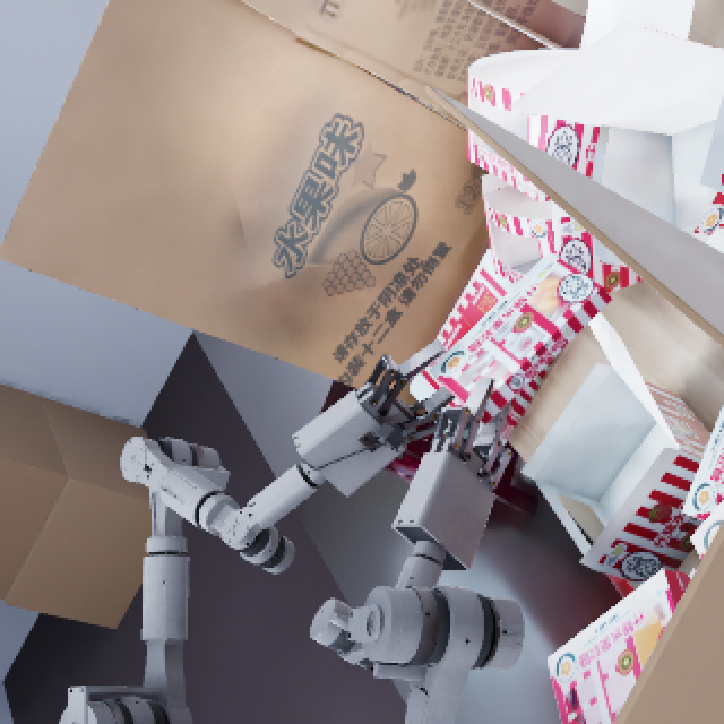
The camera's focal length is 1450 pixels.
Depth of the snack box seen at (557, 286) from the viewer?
1.67 metres

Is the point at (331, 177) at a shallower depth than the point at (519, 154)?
No

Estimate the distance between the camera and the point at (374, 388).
1.72 metres

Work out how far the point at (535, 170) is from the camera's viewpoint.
1.21 metres

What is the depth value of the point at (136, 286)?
2.26 metres

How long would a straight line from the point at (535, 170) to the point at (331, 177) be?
1.09 metres

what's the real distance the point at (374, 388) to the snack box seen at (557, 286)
0.25 metres

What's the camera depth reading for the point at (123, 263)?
2.24 metres

